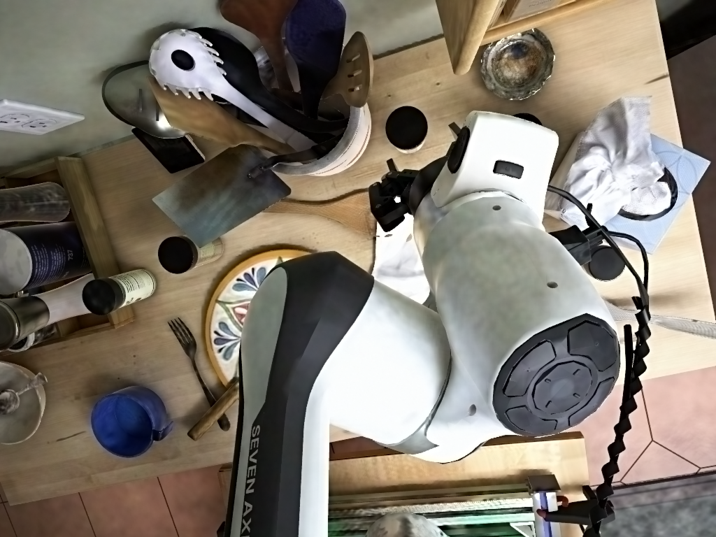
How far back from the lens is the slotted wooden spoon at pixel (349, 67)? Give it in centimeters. 45.4 centimetres
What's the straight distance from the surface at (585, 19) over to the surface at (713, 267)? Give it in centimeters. 69.5 centimetres
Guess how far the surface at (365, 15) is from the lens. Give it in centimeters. 51.8 centimetres
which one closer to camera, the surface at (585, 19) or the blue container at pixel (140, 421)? The surface at (585, 19)
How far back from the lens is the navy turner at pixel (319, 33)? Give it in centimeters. 44.5 centimetres
